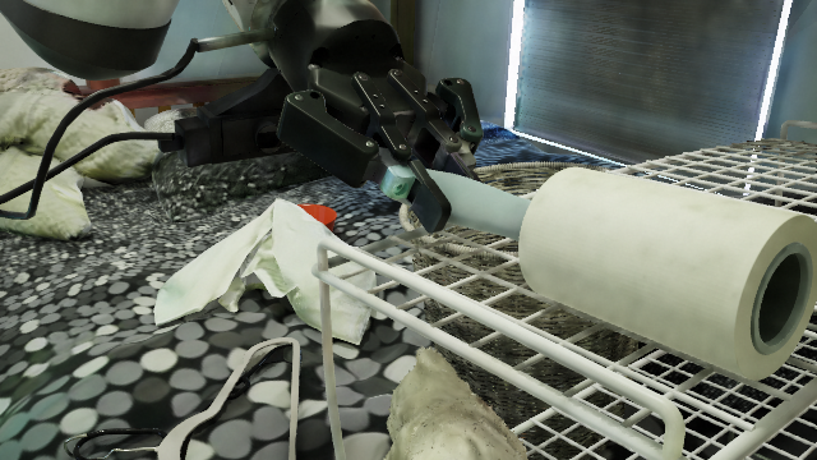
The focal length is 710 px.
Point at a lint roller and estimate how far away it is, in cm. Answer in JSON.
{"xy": [682, 295], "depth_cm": 25.4}
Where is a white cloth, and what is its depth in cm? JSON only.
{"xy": [259, 262], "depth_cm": 107.7}
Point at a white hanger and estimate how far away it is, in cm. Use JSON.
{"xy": [180, 435], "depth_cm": 76.1}
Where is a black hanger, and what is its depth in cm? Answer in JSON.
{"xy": [144, 429], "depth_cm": 77.2}
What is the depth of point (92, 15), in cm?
45.0
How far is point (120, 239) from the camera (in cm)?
130.5
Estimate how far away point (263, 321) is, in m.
1.01
